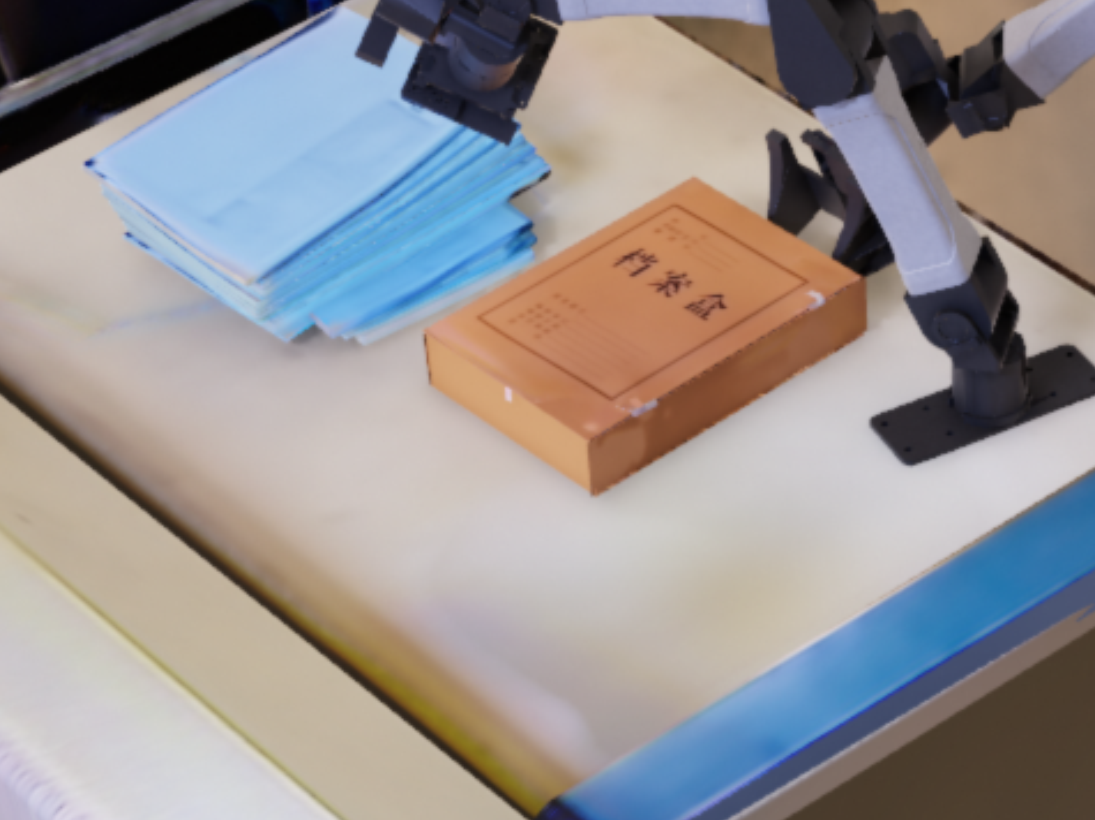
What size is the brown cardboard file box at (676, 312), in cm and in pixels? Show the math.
True size ≈ 32.1 cm
Edges: (489, 425), (799, 239)
Size in the image = √((799 - 489)² + (425 - 239)²) = 362 px
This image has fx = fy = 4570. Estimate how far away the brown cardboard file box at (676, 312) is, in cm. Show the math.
Depth = focal length × true size / size in the image = 4570 × 32.1 / 362 = 405.2 cm
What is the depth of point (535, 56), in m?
3.820
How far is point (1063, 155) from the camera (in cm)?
411.7
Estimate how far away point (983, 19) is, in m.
4.296
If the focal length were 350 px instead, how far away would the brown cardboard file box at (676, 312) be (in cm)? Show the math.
Depth = focal length × true size / size in the image = 350 × 32.1 / 362 = 31.0 cm
